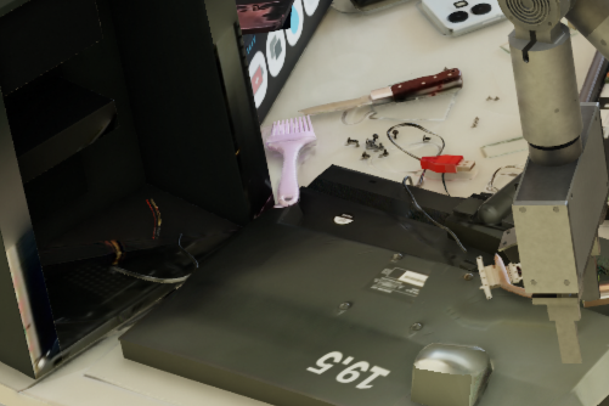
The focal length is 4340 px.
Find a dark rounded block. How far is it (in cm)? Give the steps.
Location: (444, 382)
Edge pixels: (413, 366), (484, 384)
Apparent size = sqrt((484 - 413)^2 + (384 - 366)^2) = 73 px
Actual size: about 6.1 cm
Depth = focal length * actual size / apparent size = 4340 * 6.1 / 73 = 362.7 cm
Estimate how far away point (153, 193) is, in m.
3.92
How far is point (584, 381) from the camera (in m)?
3.55
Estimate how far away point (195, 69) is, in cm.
378.6
